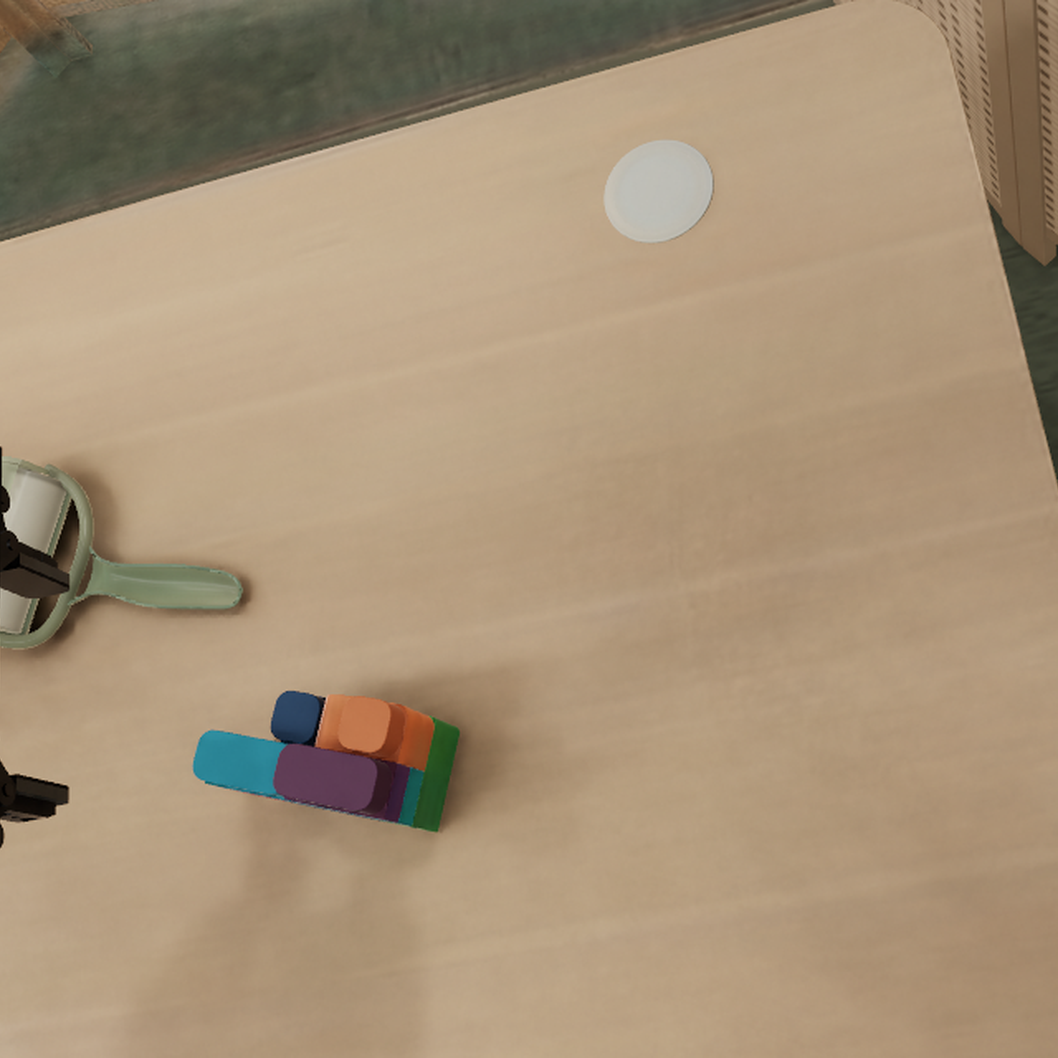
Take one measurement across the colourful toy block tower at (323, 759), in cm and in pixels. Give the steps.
Physical span ≈ 6.5 cm
Edges: (314, 808), (337, 694)
Apparent span = √((337 - 314)² + (808 - 694)²) = 116 px
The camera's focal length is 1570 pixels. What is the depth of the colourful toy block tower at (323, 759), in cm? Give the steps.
Distance = focal length × physical span / apparent span = 1570 × 6.5 / 116 = 88.0 cm
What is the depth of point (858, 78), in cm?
97.7
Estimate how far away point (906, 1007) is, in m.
0.823
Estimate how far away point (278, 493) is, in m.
1.019
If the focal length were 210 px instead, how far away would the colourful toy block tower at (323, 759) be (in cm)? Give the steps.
Distance = focal length × physical span / apparent span = 210 × 6.5 / 116 = 11.8 cm
